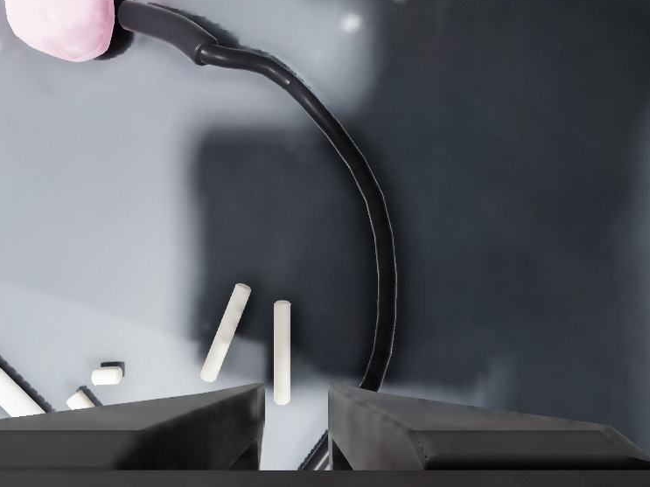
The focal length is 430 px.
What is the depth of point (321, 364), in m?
0.125
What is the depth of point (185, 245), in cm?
12.6
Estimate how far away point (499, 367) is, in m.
0.124
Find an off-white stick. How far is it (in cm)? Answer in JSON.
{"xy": [233, 316], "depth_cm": 12.1}
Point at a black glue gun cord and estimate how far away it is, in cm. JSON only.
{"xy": [196, 44], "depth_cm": 10.5}
